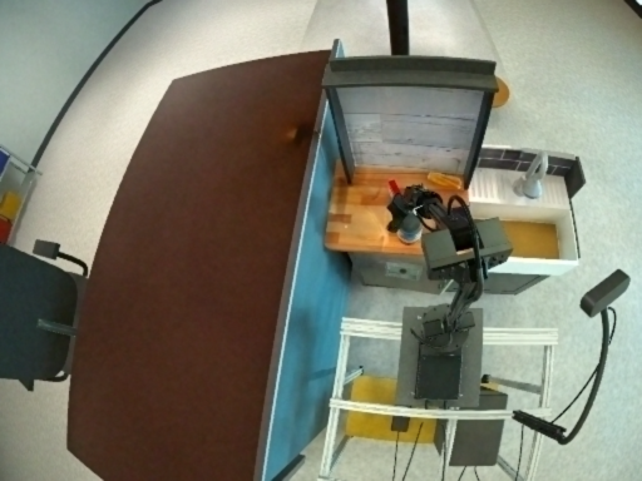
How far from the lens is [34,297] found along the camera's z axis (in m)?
0.739

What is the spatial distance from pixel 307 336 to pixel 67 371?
119.5cm

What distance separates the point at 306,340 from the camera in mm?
732

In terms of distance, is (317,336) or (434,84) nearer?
(434,84)

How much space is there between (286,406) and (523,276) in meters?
0.836

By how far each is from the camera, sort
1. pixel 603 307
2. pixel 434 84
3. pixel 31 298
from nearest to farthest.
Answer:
pixel 603 307 < pixel 434 84 < pixel 31 298

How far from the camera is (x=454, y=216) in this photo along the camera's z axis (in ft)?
1.235

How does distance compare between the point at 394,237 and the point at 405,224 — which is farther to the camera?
the point at 394,237

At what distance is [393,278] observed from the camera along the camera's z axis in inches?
42.87

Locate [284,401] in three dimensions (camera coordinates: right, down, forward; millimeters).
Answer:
(-80, 347, 592)

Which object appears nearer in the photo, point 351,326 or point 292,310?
point 292,310

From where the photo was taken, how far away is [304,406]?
741mm

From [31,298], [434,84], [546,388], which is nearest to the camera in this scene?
[434,84]

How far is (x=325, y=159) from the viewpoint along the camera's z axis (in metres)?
0.804

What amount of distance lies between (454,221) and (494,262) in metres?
0.074

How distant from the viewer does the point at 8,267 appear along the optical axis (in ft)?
2.041

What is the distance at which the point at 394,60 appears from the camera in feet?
1.663

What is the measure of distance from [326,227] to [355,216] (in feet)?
0.287

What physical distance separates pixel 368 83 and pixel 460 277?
40.7 cm

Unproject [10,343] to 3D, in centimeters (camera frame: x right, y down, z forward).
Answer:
(-106.0, 35.3, 61.0)

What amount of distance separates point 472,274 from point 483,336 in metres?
0.403

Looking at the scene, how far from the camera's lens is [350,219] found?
839 mm

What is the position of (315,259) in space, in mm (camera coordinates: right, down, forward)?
(-14, 49, 768)
